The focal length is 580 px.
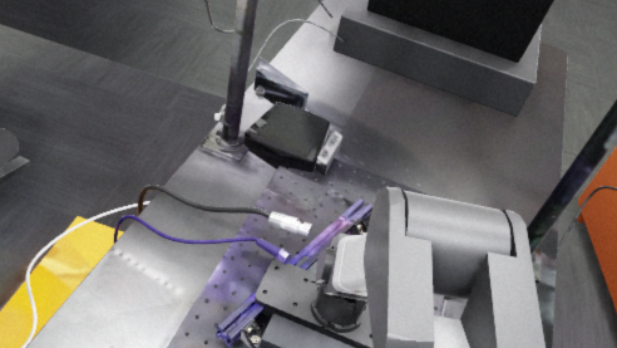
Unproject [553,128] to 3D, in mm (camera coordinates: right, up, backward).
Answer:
(504, 93, -1184)

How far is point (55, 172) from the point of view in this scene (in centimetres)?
191.9

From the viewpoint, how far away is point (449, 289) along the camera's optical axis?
0.36 metres

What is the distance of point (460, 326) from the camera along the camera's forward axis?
1.186 ft

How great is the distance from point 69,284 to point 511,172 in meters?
1.23

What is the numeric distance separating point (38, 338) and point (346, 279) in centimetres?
37.8

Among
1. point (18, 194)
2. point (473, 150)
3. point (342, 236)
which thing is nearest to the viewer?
point (342, 236)

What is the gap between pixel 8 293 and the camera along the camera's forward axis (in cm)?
158.7

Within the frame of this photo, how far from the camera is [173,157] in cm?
207.0

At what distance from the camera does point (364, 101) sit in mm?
1131

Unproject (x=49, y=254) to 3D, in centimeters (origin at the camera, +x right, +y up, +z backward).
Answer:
(-74.5, -23.1, -169.5)

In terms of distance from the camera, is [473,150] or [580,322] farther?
[580,322]

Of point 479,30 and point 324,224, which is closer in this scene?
point 324,224

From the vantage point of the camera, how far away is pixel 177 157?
6.803 ft

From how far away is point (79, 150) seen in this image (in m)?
2.01

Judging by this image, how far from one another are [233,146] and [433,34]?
512mm

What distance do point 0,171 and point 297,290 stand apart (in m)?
1.48

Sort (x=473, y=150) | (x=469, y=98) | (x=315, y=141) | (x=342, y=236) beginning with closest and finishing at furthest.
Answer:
(x=342, y=236) < (x=315, y=141) < (x=473, y=150) < (x=469, y=98)

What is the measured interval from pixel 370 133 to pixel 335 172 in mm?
149

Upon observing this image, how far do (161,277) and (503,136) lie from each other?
2.339 ft

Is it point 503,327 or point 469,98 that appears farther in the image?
point 469,98

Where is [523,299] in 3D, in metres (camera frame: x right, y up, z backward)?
(0.123, -0.072, -0.330)

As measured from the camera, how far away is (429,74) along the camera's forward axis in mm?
1196
